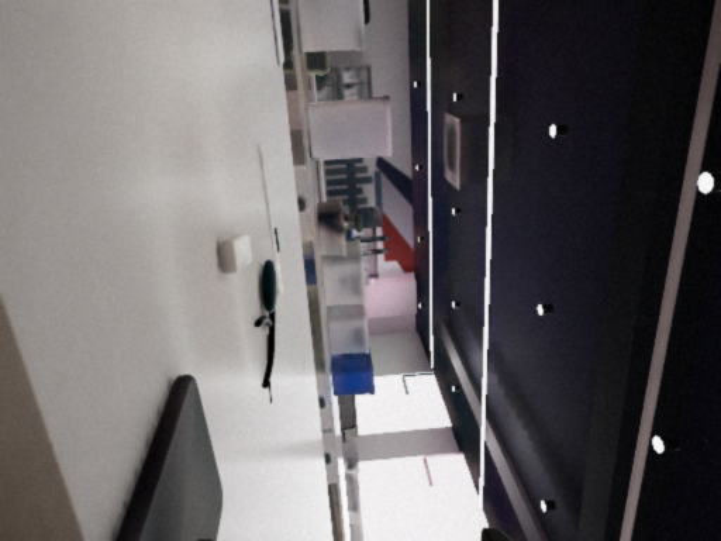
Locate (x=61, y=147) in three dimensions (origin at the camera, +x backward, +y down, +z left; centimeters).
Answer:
(-17.7, -4.0, 9.8)

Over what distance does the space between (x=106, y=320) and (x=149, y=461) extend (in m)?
0.06

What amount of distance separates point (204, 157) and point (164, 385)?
0.603ft

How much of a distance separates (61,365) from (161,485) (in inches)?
3.03

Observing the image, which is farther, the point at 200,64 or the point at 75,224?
the point at 200,64

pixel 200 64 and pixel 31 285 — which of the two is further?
pixel 200 64

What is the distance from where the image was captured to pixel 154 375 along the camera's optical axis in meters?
0.25

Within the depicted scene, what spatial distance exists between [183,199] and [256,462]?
0.906 ft

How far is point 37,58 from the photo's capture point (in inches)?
6.57

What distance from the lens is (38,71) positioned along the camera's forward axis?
0.17m

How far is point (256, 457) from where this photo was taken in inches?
19.41

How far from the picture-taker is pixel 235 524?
1.266 ft

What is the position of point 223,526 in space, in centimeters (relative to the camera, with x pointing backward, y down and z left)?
(-34.9, 16.5, 8.9)

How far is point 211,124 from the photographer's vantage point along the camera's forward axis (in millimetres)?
415

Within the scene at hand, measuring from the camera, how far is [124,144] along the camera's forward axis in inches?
9.18

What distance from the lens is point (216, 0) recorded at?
47.5cm

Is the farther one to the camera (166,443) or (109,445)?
(166,443)

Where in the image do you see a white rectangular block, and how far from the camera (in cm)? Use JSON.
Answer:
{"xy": [237, 245], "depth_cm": 41.0}
